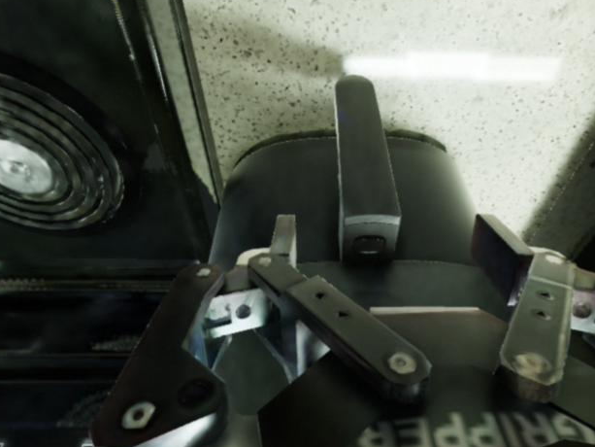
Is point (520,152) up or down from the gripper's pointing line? Down
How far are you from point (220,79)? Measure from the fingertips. About 8.4 inches
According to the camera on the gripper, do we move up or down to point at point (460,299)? Down
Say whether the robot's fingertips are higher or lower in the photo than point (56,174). Lower
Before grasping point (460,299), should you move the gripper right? Yes
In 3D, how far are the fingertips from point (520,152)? About 10.5 inches
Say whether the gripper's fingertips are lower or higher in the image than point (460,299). Higher
